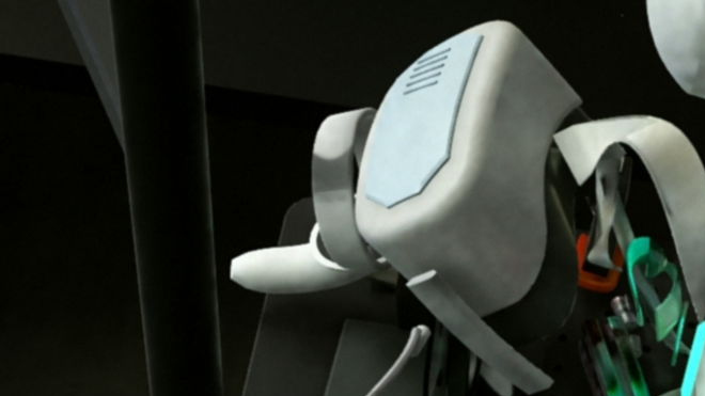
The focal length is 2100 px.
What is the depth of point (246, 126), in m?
2.512
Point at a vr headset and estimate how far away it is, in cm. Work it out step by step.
Pixel: (500, 157)
Endpoints: (463, 343), (604, 118)
Span in pixels = √((604 − 463)² + (343 − 118)²) = 266 px
Real span ≈ 14.7 cm
Distance from the camera = focal length × real span ÷ span in pixels = 2100 × 14.7 ÷ 266 = 116.1 cm
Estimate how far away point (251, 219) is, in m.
2.423
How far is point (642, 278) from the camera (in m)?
1.283
